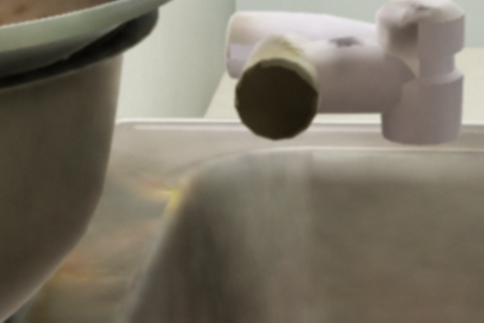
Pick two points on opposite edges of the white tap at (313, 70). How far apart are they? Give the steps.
True size ≈ 8.7 cm
Endpoints: (225, 70), (461, 70)
Size in the image = 461 - 225 = 236 px
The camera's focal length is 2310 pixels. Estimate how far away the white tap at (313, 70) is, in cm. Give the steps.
Distance = focal length * true size / size in the image = 2310 * 8.7 / 236 = 85.2 cm
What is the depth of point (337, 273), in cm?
126.9
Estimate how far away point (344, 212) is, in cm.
126.9
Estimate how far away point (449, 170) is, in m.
1.259
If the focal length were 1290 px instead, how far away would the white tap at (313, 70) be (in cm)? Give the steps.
Distance = focal length * true size / size in the image = 1290 * 8.7 / 236 = 47.6 cm
